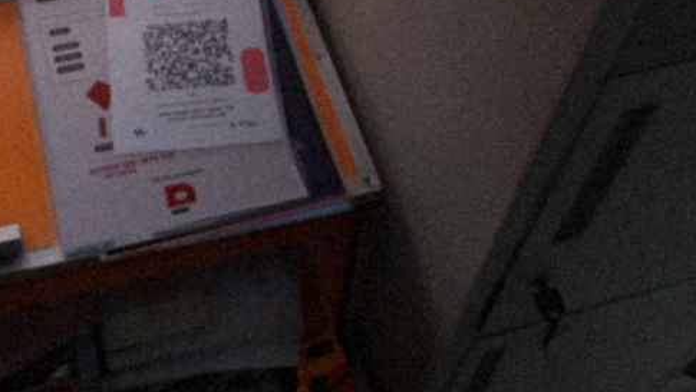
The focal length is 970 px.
Input: depth from camera for the papers at 339,207
Give it in cm. A rough figure will do.
Output: 84
Input: How far is the notice at 180,68 from me, looking through this camera, in cm? A rough figure will do.
Output: 89
Input: I want the depth gap: how far behind the leaflet at 91,218 is the locker door at 639,326, in cm? A rough figure will do.
Output: 18
Input: Estimate how far from the lens pixel 336,220 is. Give it in cm. A rough figure will do.
Output: 88
Input: In this picture, how far from the camera is pixel 306,184, in cm? A rough figure will do.
Output: 84
